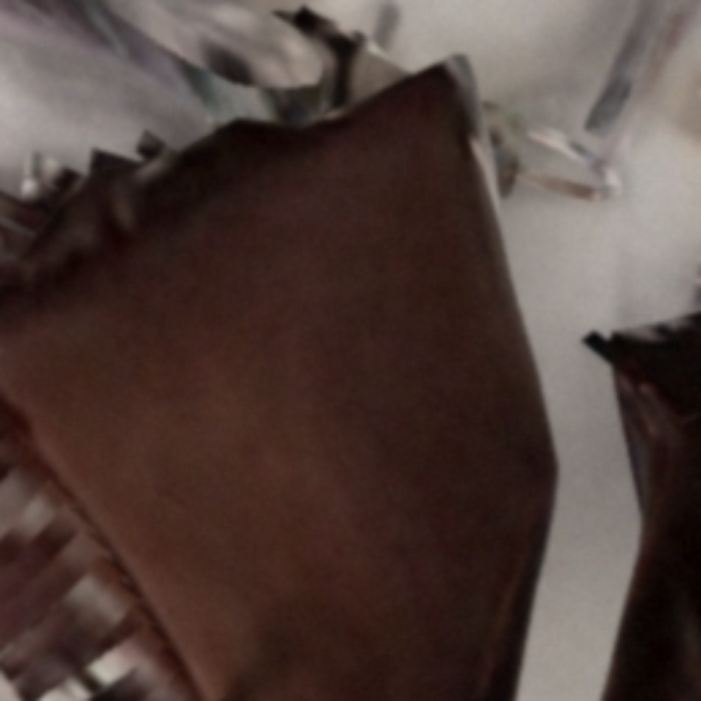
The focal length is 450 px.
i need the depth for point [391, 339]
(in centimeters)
About 12.6 cm from the camera.
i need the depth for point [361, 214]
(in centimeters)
About 13.6 cm from the camera.
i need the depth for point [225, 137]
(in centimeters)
About 15.2 cm from the camera.
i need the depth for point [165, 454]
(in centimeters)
About 14.4 cm from the camera.
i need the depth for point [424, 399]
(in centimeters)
About 12.3 cm from the camera.
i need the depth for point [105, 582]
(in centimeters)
About 15.0 cm from the camera.
